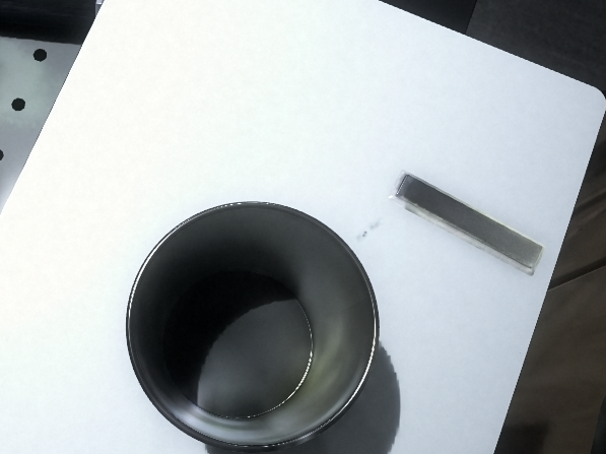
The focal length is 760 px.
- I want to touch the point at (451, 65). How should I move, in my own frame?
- About 8.2 centimetres right, 2.0 centimetres up and 21.0 centimetres forward.
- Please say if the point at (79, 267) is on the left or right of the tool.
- That's left.
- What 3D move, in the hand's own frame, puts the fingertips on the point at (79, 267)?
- The hand-frame displacement from the fingertips to the point at (79, 267) is 6.2 centimetres left, 4.5 centimetres down and 15.7 centimetres forward.
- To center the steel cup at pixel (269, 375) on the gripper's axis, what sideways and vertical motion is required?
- The alignment correction needed for the steel cup at pixel (269, 375) in gripper coordinates is 0.7 centimetres right and 7.8 centimetres down.
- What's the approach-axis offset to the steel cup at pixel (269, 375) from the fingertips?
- I'd say 13.4 centimetres.
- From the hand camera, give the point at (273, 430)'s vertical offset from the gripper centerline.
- I'd say 7.2 centimetres down.
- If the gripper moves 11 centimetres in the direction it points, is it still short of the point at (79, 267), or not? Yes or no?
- yes
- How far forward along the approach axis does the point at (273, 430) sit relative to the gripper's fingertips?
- Roughly 9.3 centimetres.
